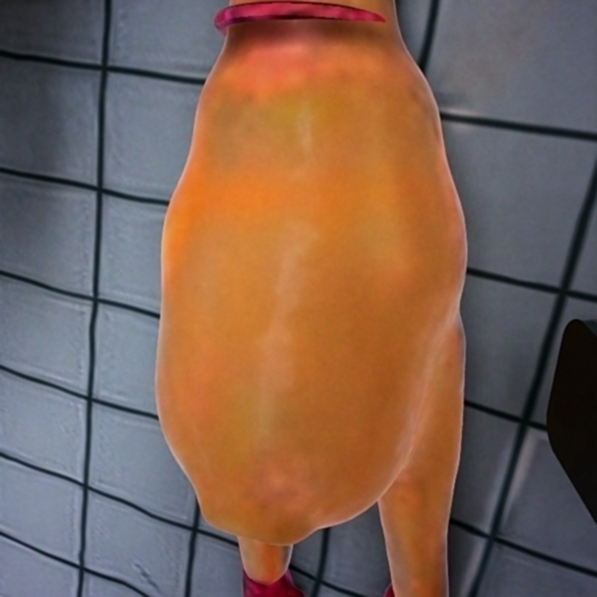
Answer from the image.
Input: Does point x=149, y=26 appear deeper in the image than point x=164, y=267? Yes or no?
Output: Yes.
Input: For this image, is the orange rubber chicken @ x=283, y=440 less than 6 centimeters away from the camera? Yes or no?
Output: No.
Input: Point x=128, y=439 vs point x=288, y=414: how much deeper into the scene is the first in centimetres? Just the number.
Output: 10.0
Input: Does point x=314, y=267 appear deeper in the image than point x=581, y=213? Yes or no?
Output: No.
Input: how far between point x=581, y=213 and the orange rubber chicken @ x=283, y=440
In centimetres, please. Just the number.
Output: 9.1
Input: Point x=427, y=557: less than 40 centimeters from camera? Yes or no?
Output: Yes.
